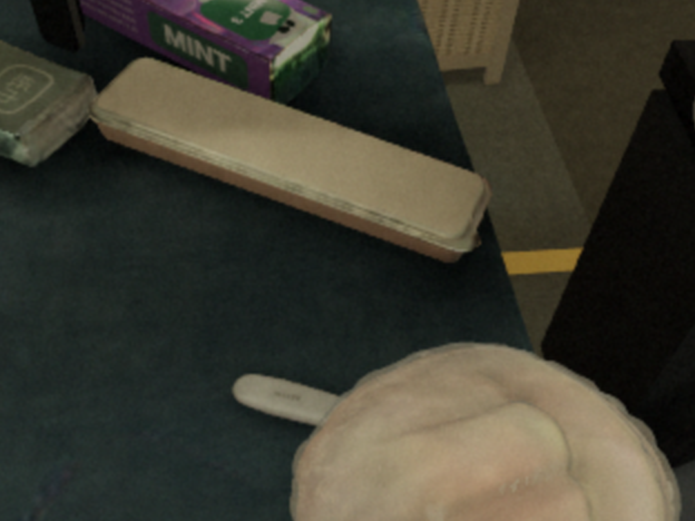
I wonder if the white toothbrush at (299, 401) is further away from the camera than the point at (259, 47).
=> nope
I wonder if the point at (341, 103) is further away from the camera than the point at (206, 370).
=> yep
I wonder if the point at (366, 168) is further away from the camera than the point at (237, 464).
=> yep
Estimate, in the real 3D scene, the distance from the white toothbrush at (299, 401) to the point at (341, 346). Report lengths in mm. Write numbers in words.
=> thirty-five millimetres
what is distance of the point at (150, 401) to the camera
Report lengths in mm. Write numbers in words.
=> three hundred fifty-four millimetres
Give me the range from the camera to the point at (341, 346). Report lengths in mm. Write numbers in words.
=> three hundred seventy-one millimetres
Tell me how far it is between the point at (341, 103) and the point at (366, 168). Report lengths in mm. Write numbers in words.
=> seventy-seven millimetres
How far apart, point to point, are the point at (259, 47) and the point at (206, 370) in mm? Write numbers in words.
=> one hundred seventy-six millimetres
